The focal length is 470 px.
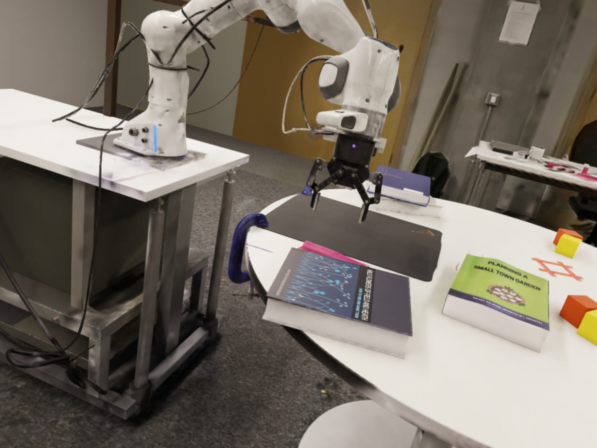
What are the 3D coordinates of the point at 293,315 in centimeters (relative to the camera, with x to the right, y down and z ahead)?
(-0.8, 14.8, 76.7)

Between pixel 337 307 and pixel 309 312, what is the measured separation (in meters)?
0.046

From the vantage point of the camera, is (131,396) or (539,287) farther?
(131,396)

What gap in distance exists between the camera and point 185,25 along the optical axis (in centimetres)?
126.0

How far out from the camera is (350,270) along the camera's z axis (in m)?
0.897

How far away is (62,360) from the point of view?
4.092ft

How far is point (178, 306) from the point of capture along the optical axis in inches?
63.07

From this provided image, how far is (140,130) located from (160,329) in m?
0.664

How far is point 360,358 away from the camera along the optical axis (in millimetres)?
726

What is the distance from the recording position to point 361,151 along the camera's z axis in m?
0.890

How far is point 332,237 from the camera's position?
1.158 m

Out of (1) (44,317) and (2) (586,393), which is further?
(1) (44,317)

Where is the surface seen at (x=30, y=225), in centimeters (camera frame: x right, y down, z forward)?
(-79.6, 0.5, 139.6)

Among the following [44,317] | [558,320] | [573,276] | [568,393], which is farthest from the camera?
[44,317]

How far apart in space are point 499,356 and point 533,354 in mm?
73

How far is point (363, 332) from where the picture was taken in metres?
0.753

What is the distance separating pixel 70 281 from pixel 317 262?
88.5cm
